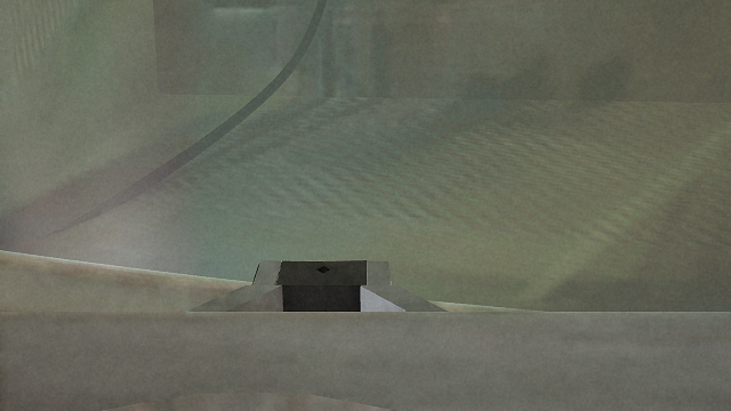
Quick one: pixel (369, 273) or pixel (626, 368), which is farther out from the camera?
pixel (369, 273)
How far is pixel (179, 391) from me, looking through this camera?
around 11.9 centimetres
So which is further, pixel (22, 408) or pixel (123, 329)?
pixel (123, 329)
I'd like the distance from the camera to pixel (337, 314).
around 14.4 centimetres
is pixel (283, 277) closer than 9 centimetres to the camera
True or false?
false
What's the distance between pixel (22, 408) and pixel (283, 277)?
around 7.3 centimetres
